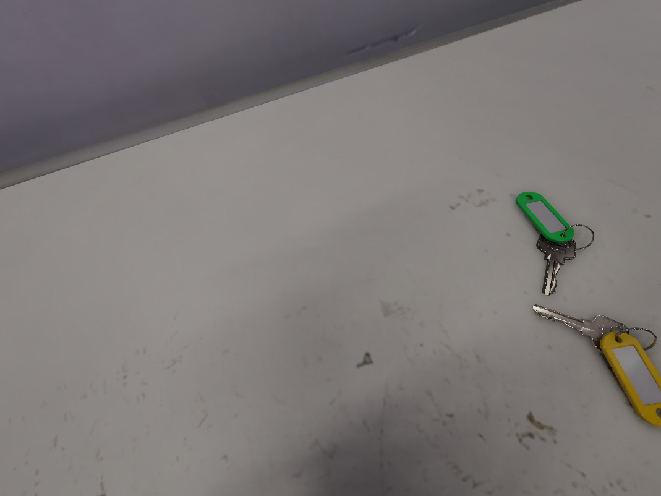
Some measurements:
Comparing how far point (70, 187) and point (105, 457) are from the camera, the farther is point (70, 187).
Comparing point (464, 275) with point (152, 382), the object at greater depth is point (464, 275).
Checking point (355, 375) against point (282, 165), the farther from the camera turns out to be point (282, 165).
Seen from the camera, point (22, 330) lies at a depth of 19.8 centimeters.
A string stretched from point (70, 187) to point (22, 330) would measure 14.0 centimeters.
